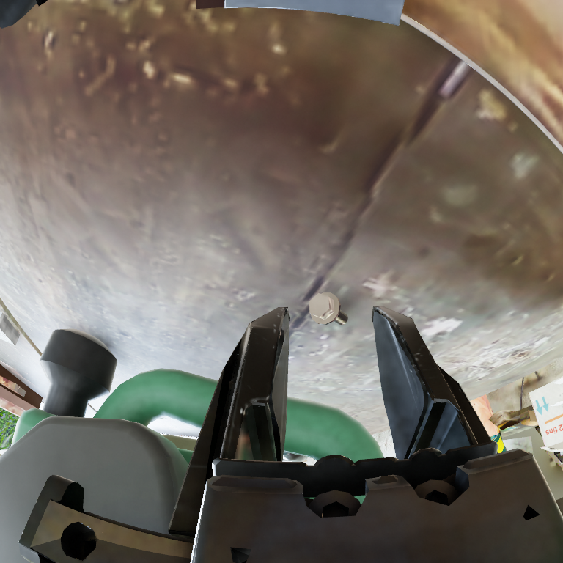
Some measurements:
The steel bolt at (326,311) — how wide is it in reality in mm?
The steel bolt at (326,311) is approximately 11 millimeters in width.
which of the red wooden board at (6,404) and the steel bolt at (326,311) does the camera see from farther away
Of the red wooden board at (6,404) and the steel bolt at (326,311), the one sitting further away is the red wooden board.
